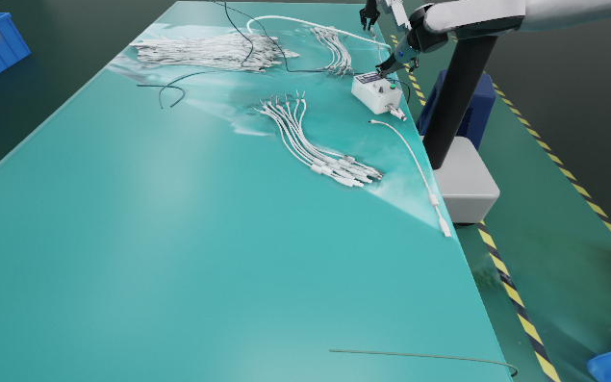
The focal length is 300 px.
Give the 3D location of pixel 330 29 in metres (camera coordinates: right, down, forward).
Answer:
(0.104, -0.671, 1.287)

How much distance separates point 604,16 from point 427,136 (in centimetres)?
83.0

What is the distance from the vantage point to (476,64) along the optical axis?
114.7 cm

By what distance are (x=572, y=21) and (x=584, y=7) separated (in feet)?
0.09

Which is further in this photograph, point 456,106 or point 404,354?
point 456,106

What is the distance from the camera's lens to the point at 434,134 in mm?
1392

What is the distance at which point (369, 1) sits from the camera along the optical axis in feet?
4.33

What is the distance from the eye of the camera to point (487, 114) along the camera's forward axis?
169.4 cm

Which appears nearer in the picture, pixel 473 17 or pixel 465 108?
pixel 473 17

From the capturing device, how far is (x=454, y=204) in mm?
1438

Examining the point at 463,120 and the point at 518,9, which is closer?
the point at 518,9

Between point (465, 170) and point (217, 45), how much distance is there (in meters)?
1.29

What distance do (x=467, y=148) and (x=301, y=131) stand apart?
1142 millimetres

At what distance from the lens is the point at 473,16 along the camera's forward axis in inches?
24.61

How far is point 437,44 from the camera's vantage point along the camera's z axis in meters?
0.69

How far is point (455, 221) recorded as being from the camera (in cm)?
153.0

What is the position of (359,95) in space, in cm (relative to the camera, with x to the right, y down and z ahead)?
(18.4, -32.3, 104.8)
